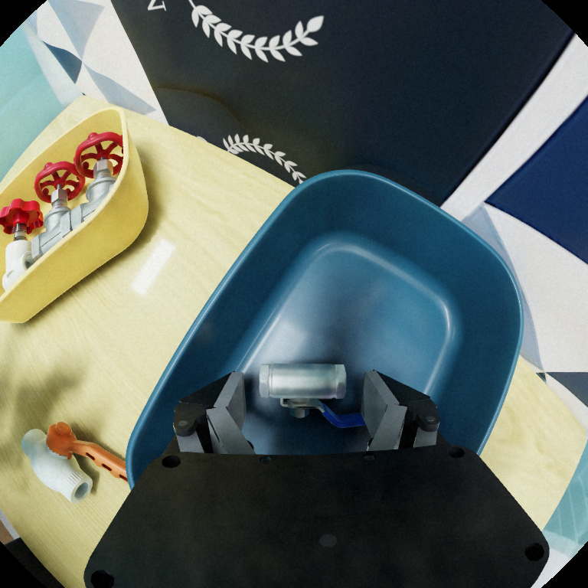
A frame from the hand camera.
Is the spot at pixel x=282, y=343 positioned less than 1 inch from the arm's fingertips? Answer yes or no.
No
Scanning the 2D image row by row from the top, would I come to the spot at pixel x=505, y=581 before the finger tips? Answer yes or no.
No.
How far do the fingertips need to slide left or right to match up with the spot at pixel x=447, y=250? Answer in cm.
That's 9.6 centimetres right.
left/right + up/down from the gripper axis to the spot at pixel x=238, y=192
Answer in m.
Move the gripper 0.054 metres left and 0.132 metres up.
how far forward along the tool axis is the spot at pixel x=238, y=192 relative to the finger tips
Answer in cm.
8.8 centimetres more.
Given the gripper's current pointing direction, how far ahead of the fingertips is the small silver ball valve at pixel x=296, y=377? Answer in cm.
0.8 centimetres more.
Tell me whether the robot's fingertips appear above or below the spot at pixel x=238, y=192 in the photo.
The robot's fingertips appear below the spot at pixel x=238, y=192 in the photo.
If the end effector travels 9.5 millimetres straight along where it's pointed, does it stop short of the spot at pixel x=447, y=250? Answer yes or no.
Yes
